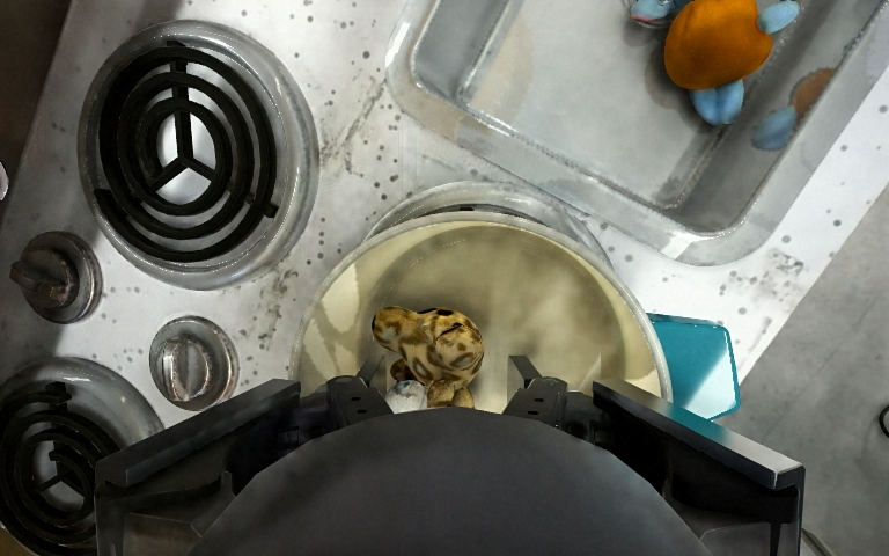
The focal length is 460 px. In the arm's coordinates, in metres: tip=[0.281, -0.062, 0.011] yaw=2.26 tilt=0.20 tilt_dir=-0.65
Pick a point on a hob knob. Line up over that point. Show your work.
Hob knob: pixel (184, 373)
Spot straight below the gripper: (451, 372)
Offset right in the picture ≈ -0.146 m
Offset up in the picture ≈ -0.014 m
Picture right, in the arm's axes = (cos(yaw), sin(yaw)) = (cos(2.26), sin(2.26)) = (-0.636, 0.772)
Picture up, in the arm's axes = (-sin(yaw), cos(yaw)) = (-0.772, -0.636)
Move = offset right · picture right + offset up · picture up = -0.146 · (-0.636, 0.772) + (-0.014) · (-0.772, -0.636) = (0.104, -0.104) m
Goal = tip + move = (0.281, -0.062) + (0.104, -0.104) = (0.385, -0.166) m
Length of the move = √(0.104² + (-0.104)²) = 0.147 m
Lined up to begin with (within 0.02 m)? 0.147 ≥ 0.02, so no
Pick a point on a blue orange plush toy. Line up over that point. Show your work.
Blue orange plush toy: pixel (718, 39)
Spot straight below the gripper: (451, 372)
Offset right in the picture ≈ 0.114 m
Offset up in the picture ≈ 0.148 m
Picture right, in the arm's axes = (cos(yaw), sin(yaw)) = (cos(2.26), sin(2.26)) = (-0.636, 0.772)
Picture up, in the arm's axes = (-sin(yaw), cos(yaw)) = (-0.772, -0.636)
Move = offset right · picture right + offset up · picture up = 0.114 · (-0.636, 0.772) + 0.148 · (-0.772, -0.636) = (-0.187, -0.006) m
Goal = tip + move = (0.281, -0.062) + (-0.187, -0.006) = (0.094, -0.068) m
Length of the move = √((-0.187)² + (-0.006)²) = 0.187 m
Lined up to begin with (within 0.02 m)? 0.187 ≥ 0.02, so no
